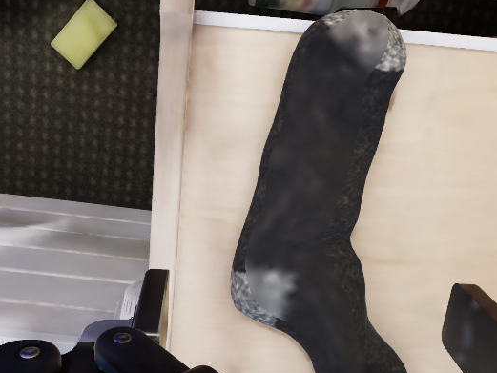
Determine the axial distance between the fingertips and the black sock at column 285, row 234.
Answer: Still 0.170 metres.
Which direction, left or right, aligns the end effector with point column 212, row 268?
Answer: Confirmed: left.
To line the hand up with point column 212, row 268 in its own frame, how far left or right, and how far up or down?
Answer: It's 0.029 metres to the left and 0.084 metres down in the gripper's frame.
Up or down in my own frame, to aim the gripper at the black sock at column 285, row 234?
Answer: Go down.
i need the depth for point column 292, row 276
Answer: About 0.353 metres from the camera.
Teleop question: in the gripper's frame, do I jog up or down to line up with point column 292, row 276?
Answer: It's down.
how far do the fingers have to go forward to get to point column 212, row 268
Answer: Point column 212, row 268: 0.192 metres.
